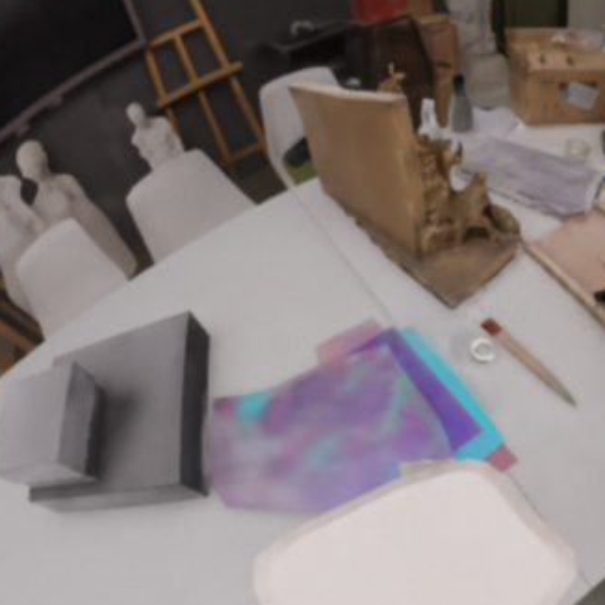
the golden-brown sculpted model seen at (x=472, y=229) depth ... 0.794 m
depth of the spot at pixel (x=398, y=566) ... 0.284 m
the golden-brown sculpted model seen at (x=472, y=229) to the spot at pixel (x=398, y=566) straight line ... 0.696 m
Euclidean the flat grey box seen at (x=156, y=470)–the spot at pixel (x=503, y=169) ... 1.082 m
farther object (the spot at pixel (x=411, y=398) | the spot at pixel (x=526, y=520)) ... the spot at pixel (x=411, y=398)
depth excess of the flat grey box seen at (x=156, y=470) over the spot at pixel (x=422, y=526) ... 0.315 m
